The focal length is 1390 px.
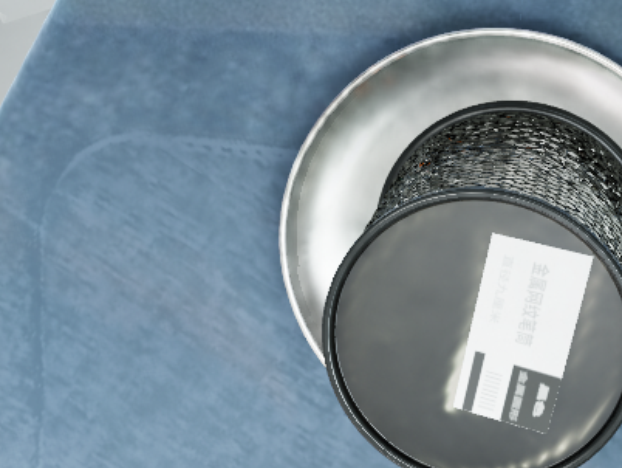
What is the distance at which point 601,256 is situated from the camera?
0.34 meters

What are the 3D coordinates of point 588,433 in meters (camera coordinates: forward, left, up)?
(0.354, -0.071, -0.051)

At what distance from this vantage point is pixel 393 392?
1.191 feet

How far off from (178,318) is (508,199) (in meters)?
0.17

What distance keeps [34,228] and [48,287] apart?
0.02 m

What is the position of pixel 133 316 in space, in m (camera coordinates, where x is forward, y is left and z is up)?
(0.485, 0.061, -0.029)

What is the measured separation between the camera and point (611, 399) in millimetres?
350

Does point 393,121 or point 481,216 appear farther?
point 393,121

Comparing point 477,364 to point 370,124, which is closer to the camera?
point 477,364

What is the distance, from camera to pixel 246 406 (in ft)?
1.59

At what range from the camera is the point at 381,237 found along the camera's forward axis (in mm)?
352

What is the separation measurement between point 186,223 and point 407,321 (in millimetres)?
134

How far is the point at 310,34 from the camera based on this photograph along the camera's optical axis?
0.44 m

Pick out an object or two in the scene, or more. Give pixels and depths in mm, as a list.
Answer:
- black mesh pen cup (421, 315): 355 mm

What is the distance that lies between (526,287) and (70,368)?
20.7cm

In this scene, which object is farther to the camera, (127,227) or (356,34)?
(127,227)

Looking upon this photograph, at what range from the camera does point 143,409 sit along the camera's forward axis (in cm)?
49.4

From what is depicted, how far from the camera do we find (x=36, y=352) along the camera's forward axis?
497 millimetres
